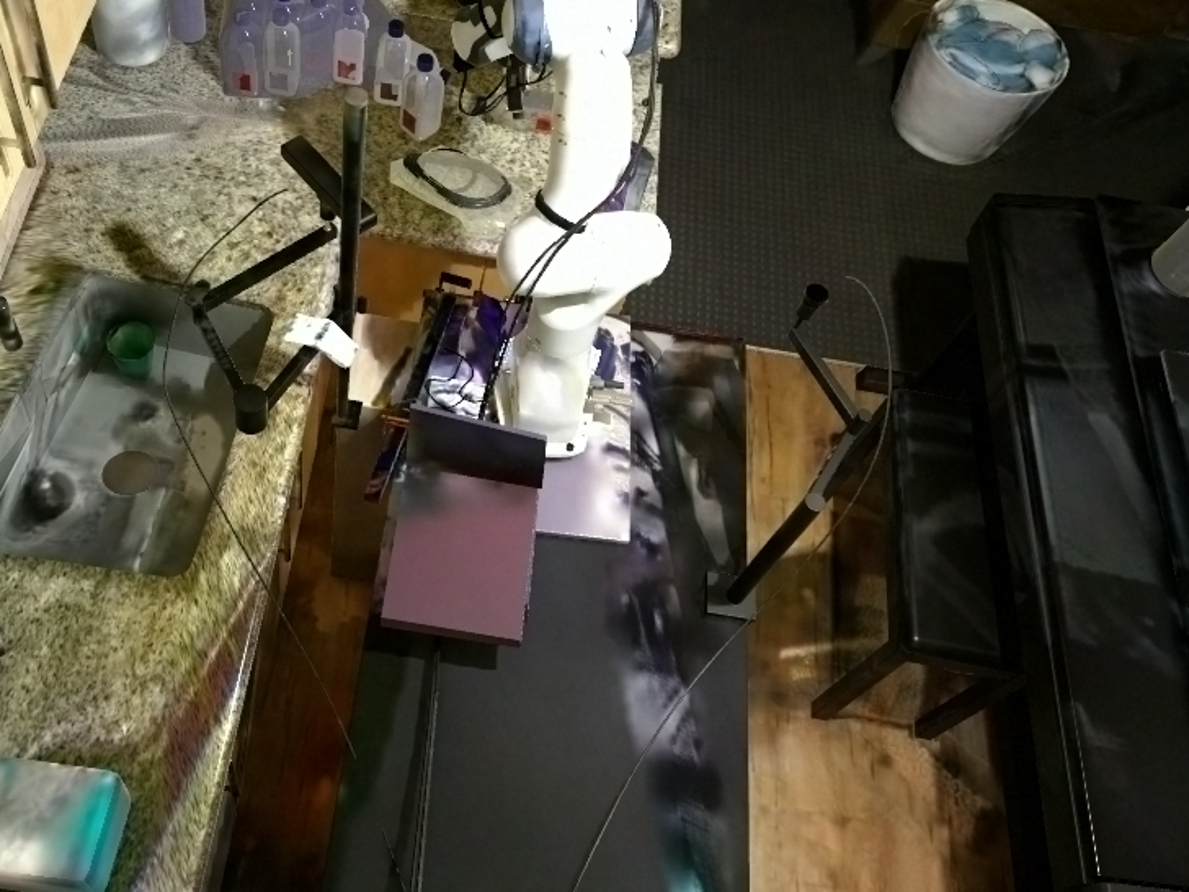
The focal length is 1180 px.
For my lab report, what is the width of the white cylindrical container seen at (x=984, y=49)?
My estimate is 1.3 feet.
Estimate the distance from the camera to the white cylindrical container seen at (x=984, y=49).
That's 11.1 feet.
